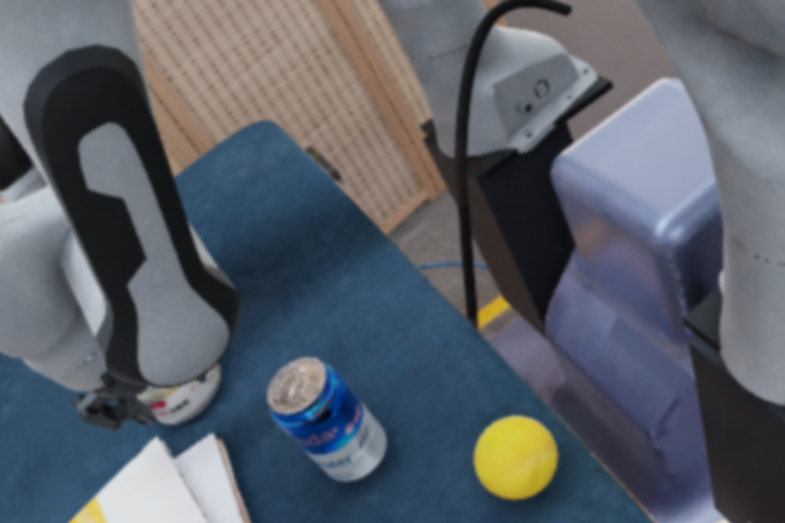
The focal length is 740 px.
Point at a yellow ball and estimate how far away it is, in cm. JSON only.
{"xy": [531, 464], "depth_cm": 50.7}
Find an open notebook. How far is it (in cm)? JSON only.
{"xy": [225, 518], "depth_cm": 65.6}
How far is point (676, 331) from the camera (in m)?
0.708
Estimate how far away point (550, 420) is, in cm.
58.2
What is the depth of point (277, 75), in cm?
172.0
